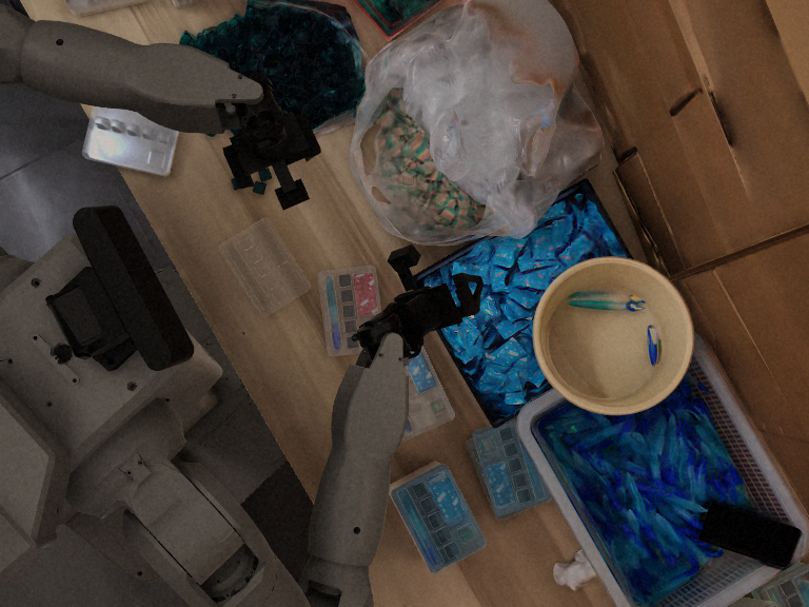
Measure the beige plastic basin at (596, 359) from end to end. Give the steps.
True size ≈ 26.0 cm
Edge pixels: (532, 335), (694, 335)
Size in the image = 694 - 532 = 162 px
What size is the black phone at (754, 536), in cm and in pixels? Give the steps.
True size ≈ 15.8 cm
Edge pixels: (703, 520), (795, 549)
Size in the image = √((795 - 703)² + (549 - 520)²) = 96 px
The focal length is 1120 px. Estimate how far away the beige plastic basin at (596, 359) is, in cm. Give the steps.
Distance = focal length · true size / size in the image = 1120 · 26.0 / 162 = 179.8 cm
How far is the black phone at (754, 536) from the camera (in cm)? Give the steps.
Distance = focal length · true size / size in the image = 1120 · 15.8 / 96 = 184.3 cm
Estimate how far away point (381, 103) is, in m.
2.001
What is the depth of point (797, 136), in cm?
131.7
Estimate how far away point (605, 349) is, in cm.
188.4
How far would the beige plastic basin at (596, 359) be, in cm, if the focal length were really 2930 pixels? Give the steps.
Distance = focal length · true size / size in the image = 2930 · 26.0 / 162 = 470.2 cm
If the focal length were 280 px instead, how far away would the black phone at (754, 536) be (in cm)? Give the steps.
Distance = focal length · true size / size in the image = 280 · 15.8 / 96 = 46.1 cm
